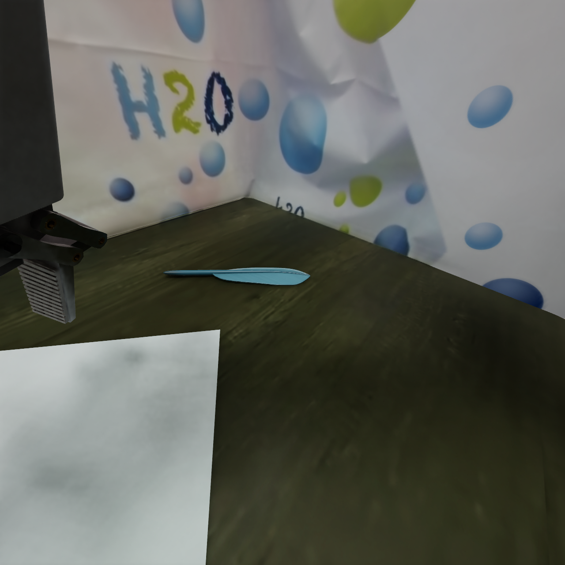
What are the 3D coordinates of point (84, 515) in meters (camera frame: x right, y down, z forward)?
(-0.117, 0.137, 0.141)

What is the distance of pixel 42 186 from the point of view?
0.317 feet

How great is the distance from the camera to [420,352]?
0.799ft

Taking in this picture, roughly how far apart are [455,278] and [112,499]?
1.419ft

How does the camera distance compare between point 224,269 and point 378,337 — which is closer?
point 378,337

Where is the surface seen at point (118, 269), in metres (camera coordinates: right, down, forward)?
(-0.227, -0.019, 0.331)

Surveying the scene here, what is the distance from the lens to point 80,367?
21.4 cm

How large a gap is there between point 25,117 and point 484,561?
0.29 m

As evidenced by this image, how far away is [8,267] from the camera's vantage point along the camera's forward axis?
0.354 feet

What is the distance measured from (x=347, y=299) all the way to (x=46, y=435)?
29.7 cm

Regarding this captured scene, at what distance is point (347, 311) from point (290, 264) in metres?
0.12

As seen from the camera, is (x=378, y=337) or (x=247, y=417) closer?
(x=247, y=417)

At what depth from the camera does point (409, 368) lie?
0.23 metres

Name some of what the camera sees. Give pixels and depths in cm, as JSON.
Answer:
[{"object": "blue feather quill pen", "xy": [267, 273], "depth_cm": 33.3}]

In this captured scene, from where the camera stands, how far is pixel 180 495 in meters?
0.15

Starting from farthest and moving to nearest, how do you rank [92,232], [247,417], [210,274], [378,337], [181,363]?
[210,274]
[378,337]
[181,363]
[247,417]
[92,232]

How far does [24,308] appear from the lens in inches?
10.51

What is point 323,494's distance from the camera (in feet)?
0.51
